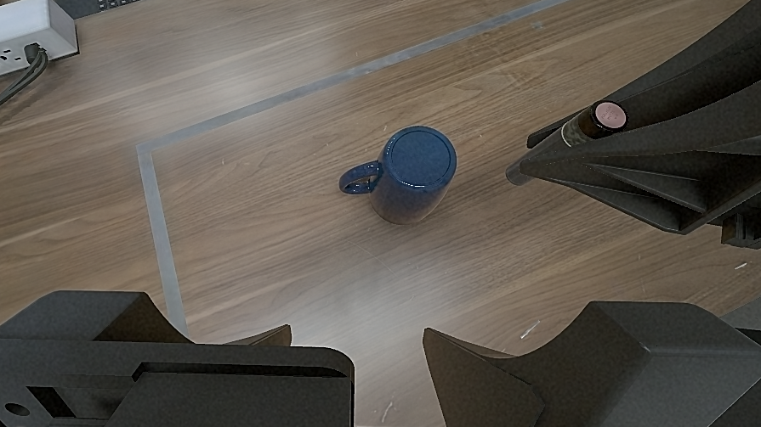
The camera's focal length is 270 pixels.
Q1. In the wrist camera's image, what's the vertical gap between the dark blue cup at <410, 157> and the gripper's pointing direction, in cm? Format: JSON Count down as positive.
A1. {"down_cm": -6.0}

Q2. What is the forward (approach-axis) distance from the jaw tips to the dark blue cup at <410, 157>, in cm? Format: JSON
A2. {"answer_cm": 14.3}

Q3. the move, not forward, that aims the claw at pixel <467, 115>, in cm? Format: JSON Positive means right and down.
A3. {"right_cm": 15.3, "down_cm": -7.6}

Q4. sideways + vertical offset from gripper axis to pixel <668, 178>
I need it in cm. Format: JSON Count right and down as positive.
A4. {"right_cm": 14.6, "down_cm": -8.5}

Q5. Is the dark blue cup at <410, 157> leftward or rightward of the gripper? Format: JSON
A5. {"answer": "right"}

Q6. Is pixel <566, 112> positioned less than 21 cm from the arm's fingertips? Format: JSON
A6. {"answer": false}

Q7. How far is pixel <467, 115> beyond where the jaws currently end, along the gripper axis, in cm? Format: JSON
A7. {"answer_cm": 30.1}

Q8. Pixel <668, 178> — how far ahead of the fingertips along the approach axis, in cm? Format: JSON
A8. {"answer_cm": 2.0}

